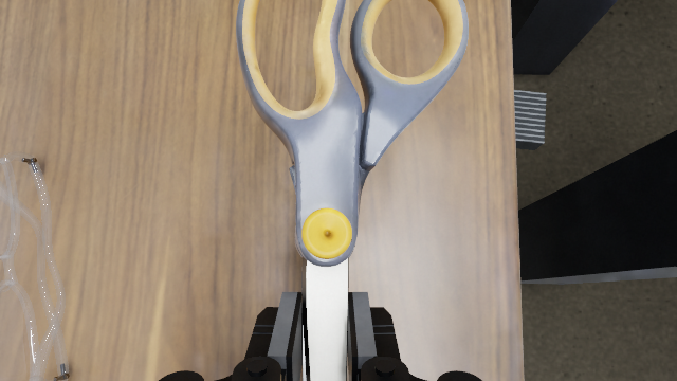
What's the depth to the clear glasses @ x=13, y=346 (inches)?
Its depth is about 11.0 in.
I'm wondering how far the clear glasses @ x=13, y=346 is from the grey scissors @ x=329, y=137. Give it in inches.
My estimate is 8.9 in.
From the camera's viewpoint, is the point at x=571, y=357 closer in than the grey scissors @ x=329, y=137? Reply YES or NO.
NO.
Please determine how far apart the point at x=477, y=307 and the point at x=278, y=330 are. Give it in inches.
Roughly 7.6 in.
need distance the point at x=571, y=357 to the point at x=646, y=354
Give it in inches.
6.4 in or so.
